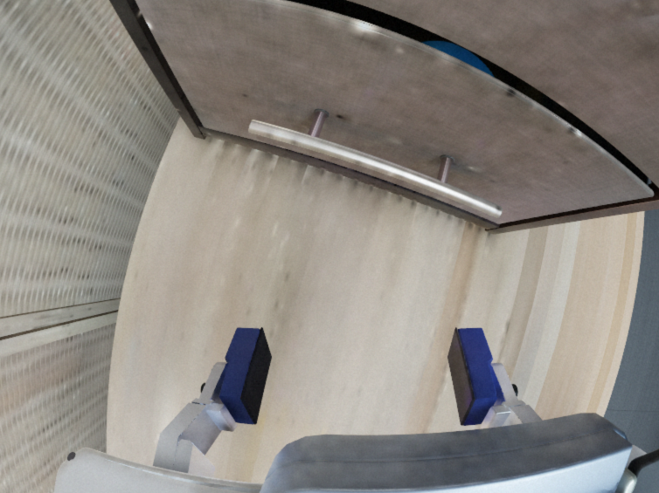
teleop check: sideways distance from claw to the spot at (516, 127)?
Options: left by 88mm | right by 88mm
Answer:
right by 88mm
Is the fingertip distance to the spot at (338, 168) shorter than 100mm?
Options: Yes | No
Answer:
No
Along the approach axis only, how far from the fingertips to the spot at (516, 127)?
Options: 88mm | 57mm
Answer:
88mm
